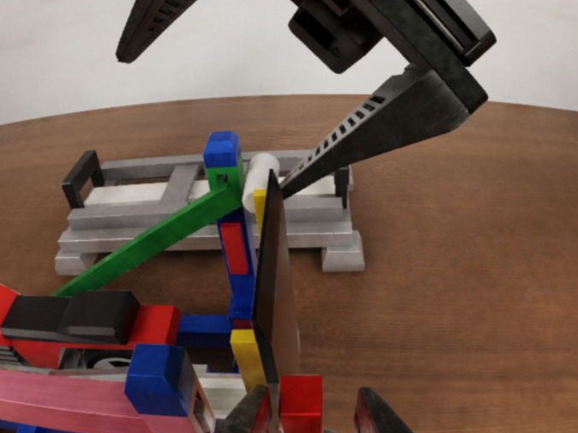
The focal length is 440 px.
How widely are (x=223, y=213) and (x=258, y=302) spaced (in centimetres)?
7.2

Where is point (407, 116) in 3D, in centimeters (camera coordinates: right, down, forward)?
(3.7, -3.2, 13.5)

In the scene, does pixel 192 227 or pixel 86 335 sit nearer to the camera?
pixel 86 335

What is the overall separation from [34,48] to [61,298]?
0.515 m

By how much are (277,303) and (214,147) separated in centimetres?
6.6

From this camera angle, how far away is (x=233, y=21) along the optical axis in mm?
496

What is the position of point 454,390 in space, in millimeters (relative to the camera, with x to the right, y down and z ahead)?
(89, 93, 214)

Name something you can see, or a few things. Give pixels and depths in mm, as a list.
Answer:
- brace (199,210): 167 mm

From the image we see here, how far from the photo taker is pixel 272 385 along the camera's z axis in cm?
11.2

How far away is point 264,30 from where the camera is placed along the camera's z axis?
1.644 feet

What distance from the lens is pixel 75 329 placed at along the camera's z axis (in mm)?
145

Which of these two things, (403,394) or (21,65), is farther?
(21,65)

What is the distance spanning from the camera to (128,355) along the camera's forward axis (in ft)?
0.524

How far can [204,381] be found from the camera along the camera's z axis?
0.191 metres

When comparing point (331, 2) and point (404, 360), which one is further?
point (404, 360)

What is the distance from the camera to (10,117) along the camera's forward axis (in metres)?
0.583

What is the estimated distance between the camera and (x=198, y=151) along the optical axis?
44.2 cm

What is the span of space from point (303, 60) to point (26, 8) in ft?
1.255
